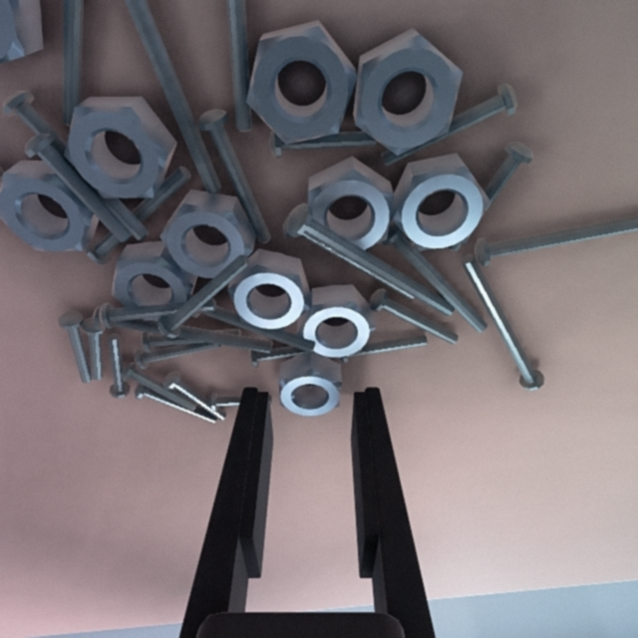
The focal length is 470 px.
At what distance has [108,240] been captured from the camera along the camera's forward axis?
0.107 meters

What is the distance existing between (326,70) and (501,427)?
0.127 metres

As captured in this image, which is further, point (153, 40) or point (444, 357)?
point (444, 357)

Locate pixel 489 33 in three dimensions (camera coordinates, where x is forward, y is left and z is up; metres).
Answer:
(0.086, -0.032, 0.053)

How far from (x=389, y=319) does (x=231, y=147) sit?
0.061 metres

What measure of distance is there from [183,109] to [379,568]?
0.333ft

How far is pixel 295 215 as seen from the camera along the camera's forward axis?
0.302 ft

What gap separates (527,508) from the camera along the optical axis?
0.631ft

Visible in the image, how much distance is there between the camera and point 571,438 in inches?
6.39

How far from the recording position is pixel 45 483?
180mm

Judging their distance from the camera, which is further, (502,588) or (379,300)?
(502,588)

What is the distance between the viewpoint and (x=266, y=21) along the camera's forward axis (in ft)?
0.277

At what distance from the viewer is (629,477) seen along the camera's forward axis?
17.8 cm

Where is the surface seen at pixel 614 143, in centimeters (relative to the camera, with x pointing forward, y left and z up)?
(9.8, -6.2, 3.7)

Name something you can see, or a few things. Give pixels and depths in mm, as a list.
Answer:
- metal fastener [451, 294]: 118 mm
- nut [289, 371]: 132 mm

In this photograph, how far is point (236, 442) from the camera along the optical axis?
0.115 metres

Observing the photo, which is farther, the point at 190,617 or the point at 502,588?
the point at 502,588

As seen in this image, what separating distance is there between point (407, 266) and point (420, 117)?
3.9 cm
